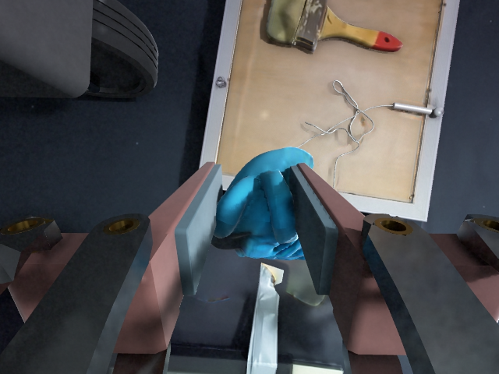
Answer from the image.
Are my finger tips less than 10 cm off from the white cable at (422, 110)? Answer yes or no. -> No
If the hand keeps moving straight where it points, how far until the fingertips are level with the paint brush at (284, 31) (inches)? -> Estimated 9.5 in.
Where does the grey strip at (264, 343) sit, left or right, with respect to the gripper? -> Right, judging by the image.
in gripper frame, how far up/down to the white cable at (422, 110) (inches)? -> You'd move 1.0 in up.
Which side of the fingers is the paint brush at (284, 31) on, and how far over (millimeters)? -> Roughly 37 mm to the right.
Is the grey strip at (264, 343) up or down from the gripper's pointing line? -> It's down in the gripper's frame.
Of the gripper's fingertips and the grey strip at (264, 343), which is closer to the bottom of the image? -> The grey strip at (264, 343) is nearer the bottom of the image than the gripper's fingertips.
